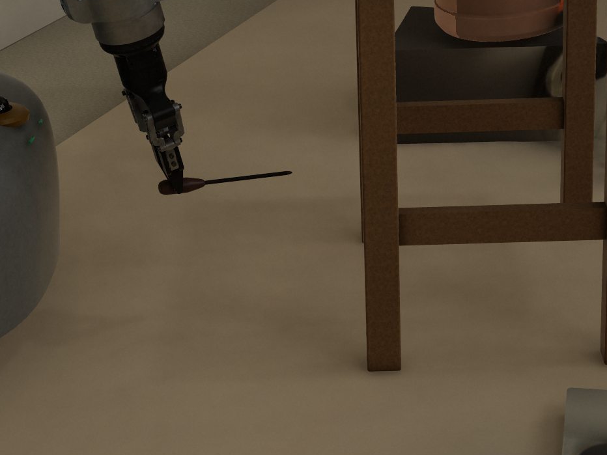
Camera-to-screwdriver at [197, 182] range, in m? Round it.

1.9 metres or so.

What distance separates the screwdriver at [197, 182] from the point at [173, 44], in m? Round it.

Somewhere around 1.2 metres.

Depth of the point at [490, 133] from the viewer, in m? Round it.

2.5 metres.

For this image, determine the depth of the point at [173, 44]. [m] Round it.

Close to 3.1 metres.

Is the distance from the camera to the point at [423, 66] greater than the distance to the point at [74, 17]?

Yes

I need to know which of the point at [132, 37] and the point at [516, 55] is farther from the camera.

The point at [516, 55] is the farther one.

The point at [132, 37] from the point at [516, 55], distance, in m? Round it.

It comes to 0.8 metres.

